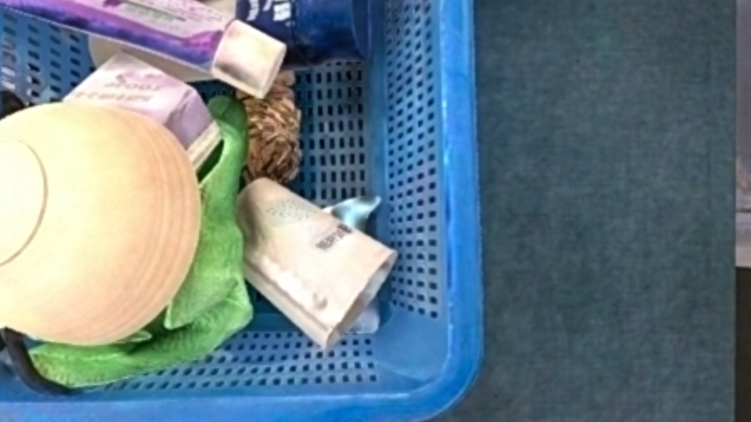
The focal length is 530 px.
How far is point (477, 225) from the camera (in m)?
0.266
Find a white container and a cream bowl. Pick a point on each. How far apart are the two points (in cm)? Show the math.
White container: pixel (306, 283), depth ≈ 28.4 cm
Cream bowl: pixel (40, 253), depth ≈ 20.1 cm
Difference in the image plane ≈ 9.8 cm
Depth difference = 28.4 - 20.1 = 8.3 cm
Straight-line distance = sqrt(difference in the image plane^2 + depth difference^2) = sqrt(9.8^2 + 8.3^2) = 12.8 cm
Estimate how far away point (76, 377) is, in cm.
27.0
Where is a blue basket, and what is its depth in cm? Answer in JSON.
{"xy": [432, 372], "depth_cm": 26.7}
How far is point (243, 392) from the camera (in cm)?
26.6
